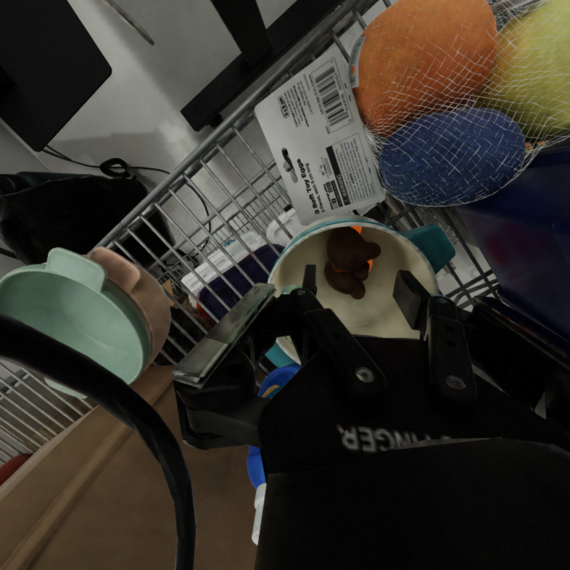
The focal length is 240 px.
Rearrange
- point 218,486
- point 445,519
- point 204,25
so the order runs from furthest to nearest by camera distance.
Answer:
1. point 204,25
2. point 218,486
3. point 445,519

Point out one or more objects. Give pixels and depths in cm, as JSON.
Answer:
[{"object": "dark brown plush toy", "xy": [341, 254], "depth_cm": 17.6}, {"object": "pink pot", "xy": [150, 296], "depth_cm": 21.4}]

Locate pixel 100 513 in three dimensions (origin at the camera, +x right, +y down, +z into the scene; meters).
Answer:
(-0.127, 0.157, 0.210)

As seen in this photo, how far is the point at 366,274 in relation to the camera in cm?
18.1

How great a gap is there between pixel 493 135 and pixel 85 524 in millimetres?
358

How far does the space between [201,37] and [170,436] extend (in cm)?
109.9

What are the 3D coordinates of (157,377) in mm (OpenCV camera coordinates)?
(-131, 92, 290)

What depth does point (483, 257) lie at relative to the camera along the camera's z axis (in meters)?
0.87

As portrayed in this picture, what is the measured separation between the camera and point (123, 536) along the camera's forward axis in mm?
212

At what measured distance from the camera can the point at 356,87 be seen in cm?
12.9

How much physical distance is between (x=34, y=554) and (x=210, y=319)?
0.58 m

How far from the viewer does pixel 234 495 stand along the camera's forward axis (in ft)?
0.87

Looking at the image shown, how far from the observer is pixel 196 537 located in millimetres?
235

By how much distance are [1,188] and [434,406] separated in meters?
1.11

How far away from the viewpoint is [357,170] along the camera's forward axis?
15.5cm

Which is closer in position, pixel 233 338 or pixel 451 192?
pixel 233 338

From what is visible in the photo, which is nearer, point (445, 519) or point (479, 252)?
point (445, 519)

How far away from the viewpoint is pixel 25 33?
776 mm
